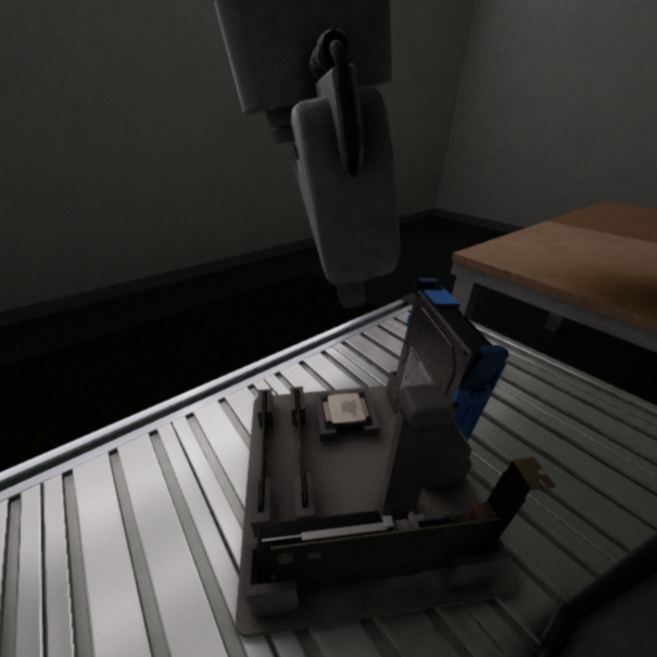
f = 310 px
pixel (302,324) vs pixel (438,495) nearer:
Pixel (438,495)
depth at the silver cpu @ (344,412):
13.4in
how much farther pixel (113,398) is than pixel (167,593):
45.5in
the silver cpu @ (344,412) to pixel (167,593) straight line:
8.2in
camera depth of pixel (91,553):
9.6in
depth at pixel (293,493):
11.1in
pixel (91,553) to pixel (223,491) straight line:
4.1in
